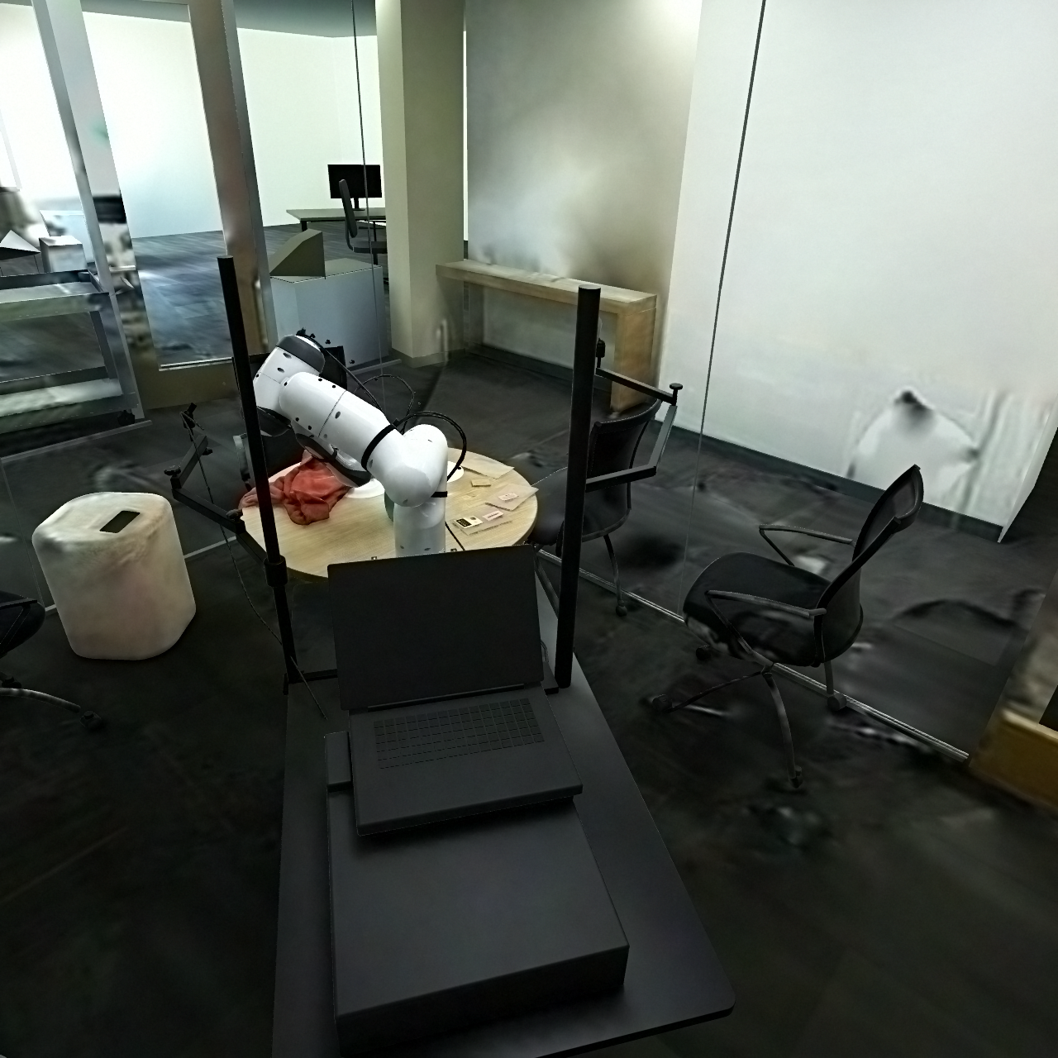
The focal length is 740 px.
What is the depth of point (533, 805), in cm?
115.0
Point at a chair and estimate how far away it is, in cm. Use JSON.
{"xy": [796, 630], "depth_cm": 228.3}
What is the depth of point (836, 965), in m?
1.83
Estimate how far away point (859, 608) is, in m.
2.32
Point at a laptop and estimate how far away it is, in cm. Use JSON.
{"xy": [459, 693], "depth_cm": 129.4}
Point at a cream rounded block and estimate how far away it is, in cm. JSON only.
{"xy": [124, 570], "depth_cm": 254.6}
